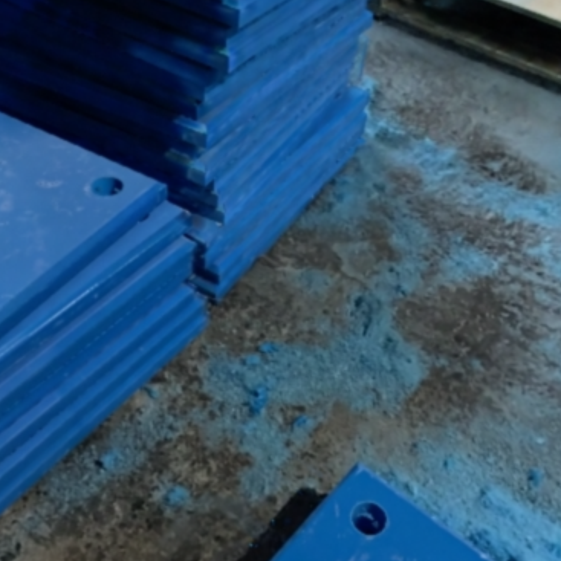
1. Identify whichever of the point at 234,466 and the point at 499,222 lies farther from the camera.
the point at 499,222
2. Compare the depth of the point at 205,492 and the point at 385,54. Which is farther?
the point at 385,54
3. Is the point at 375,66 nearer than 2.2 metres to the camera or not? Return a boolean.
true
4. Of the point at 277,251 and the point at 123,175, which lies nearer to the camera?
the point at 123,175
